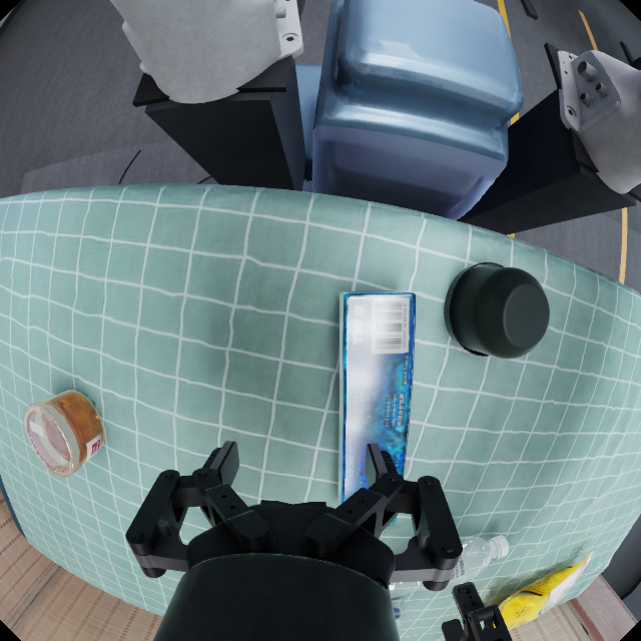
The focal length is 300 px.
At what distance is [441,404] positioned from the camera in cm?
26.0

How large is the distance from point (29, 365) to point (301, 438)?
364 mm

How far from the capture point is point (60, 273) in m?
0.247

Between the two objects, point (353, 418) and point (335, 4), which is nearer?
point (353, 418)

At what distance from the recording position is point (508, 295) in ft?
0.586

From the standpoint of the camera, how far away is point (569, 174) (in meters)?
0.255

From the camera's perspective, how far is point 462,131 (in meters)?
0.292

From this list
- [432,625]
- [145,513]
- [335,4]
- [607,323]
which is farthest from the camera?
[432,625]

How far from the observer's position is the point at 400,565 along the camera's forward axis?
88 millimetres

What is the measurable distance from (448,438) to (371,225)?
0.699ft

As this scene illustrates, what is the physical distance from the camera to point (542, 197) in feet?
1.135

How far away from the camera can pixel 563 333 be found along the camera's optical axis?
25.1 centimetres

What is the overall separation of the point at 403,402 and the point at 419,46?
0.348m

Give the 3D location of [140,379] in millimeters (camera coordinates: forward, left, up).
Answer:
(258, 177, -58)

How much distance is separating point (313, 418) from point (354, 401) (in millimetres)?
68

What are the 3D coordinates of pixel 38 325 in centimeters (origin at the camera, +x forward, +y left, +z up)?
(25.3, 34.2, -0.5)

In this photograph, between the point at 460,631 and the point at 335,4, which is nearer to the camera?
the point at 460,631
